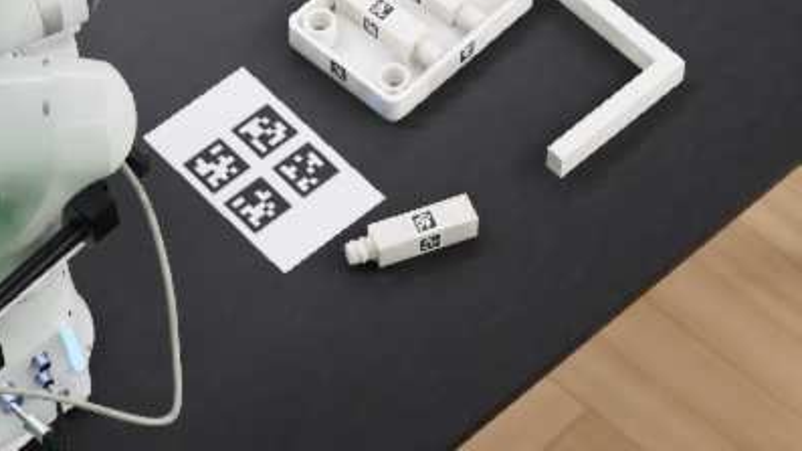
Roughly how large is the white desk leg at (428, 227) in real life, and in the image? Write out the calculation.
Physical size ~ 13.0 cm
Endpoints: (345, 256), (476, 212)
Apparent size = sqrt((476 - 345)**2 + (256 - 212)**2) = 138 px
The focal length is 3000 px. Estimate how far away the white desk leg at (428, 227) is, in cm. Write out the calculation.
Distance = focal length * physical size / apparent size = 3000 * 13.0 / 138 = 282.6 cm
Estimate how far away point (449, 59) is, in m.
2.928
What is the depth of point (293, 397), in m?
2.739
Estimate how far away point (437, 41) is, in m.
2.970
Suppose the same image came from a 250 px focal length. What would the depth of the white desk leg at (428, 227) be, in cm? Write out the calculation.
Distance = focal length * physical size / apparent size = 250 * 13.0 / 138 = 23.6 cm
